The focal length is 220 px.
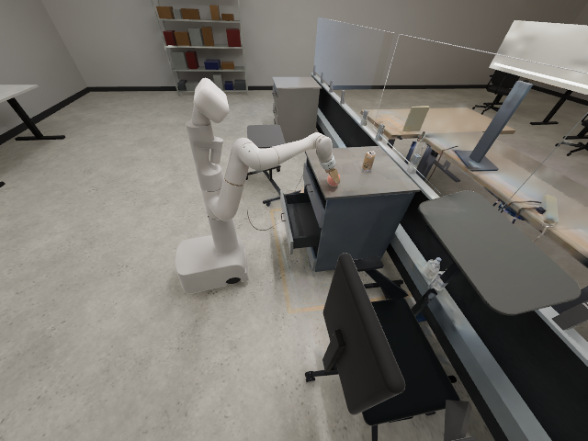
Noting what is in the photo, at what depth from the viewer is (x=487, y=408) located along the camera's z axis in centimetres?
119.6

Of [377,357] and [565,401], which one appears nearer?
[377,357]

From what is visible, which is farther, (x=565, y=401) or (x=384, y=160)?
(x=384, y=160)

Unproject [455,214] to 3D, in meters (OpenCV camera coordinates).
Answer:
(0.757, -0.028, 1.048)

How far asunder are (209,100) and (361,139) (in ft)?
5.927

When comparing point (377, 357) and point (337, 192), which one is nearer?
point (377, 357)

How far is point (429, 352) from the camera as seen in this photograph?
1084 millimetres

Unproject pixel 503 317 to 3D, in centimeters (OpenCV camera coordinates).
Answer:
(100.6, 46.5, 107.0)

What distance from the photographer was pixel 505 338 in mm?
1070

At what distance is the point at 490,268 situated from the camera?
0.849m

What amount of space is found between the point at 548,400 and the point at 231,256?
5.785 feet

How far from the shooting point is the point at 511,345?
104.8 centimetres

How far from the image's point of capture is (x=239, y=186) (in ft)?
3.914

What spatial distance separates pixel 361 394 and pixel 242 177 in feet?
3.369

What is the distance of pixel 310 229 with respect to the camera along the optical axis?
1.803 meters

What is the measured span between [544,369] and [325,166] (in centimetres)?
130.2

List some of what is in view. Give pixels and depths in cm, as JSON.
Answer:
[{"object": "small side table", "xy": [503, 279], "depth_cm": 81.3}, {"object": "office chair", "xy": [370, 333], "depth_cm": 61.9}]

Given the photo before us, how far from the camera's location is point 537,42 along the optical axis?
4.780ft
